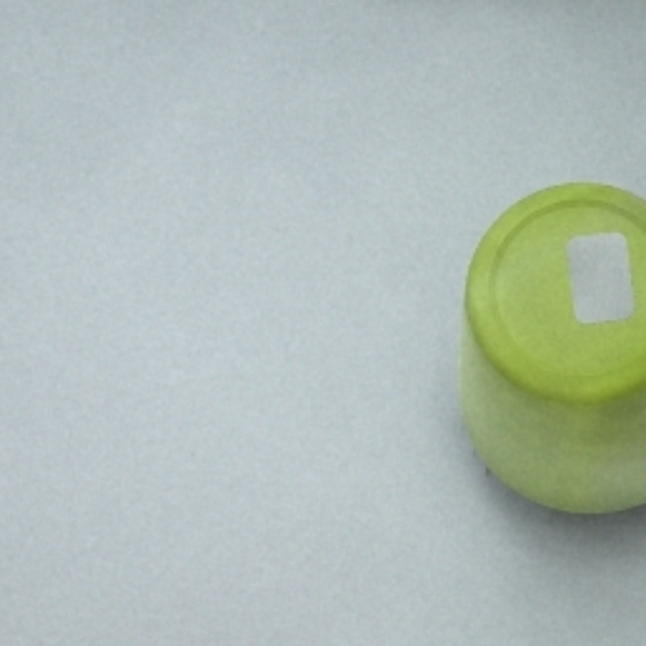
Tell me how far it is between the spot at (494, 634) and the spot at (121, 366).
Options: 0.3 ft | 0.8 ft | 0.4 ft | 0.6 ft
0.4 ft
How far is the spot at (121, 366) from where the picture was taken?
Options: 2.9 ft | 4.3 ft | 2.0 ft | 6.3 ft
4.3 ft
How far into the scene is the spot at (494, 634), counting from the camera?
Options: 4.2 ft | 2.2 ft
4.2 ft
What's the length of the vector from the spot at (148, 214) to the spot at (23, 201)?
0.1 ft
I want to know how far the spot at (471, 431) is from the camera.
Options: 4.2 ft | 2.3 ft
4.2 ft
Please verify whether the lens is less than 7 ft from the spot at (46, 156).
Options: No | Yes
Yes
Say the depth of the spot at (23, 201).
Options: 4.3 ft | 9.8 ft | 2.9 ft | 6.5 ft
4.3 ft
